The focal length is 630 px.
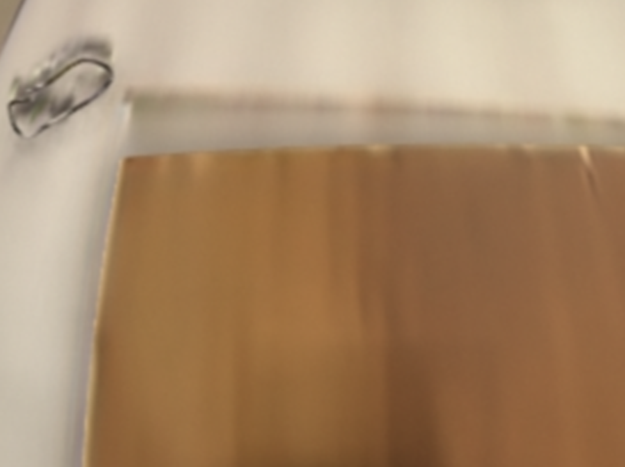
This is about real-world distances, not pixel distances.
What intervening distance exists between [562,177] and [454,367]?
6.2cm

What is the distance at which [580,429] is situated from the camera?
133 mm

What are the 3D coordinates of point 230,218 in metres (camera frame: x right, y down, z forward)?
(-0.021, -0.004, 0.161)

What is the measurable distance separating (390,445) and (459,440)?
0.016 metres

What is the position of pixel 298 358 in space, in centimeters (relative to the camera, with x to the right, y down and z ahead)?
(-0.3, 2.9, 14.5)

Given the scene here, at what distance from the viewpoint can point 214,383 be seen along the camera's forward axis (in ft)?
0.472

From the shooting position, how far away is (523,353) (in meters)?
0.142

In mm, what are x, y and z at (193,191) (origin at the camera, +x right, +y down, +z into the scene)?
(-32, -11, 165)

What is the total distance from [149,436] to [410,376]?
6.2 centimetres

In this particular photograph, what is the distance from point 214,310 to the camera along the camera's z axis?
151mm

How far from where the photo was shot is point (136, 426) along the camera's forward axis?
0.460 feet

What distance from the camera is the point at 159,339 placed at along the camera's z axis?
0.488 feet

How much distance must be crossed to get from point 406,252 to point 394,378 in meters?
0.032

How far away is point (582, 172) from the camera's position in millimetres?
162

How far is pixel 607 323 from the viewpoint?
0.143 meters

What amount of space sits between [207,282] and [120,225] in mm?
30

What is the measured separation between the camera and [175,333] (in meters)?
0.149
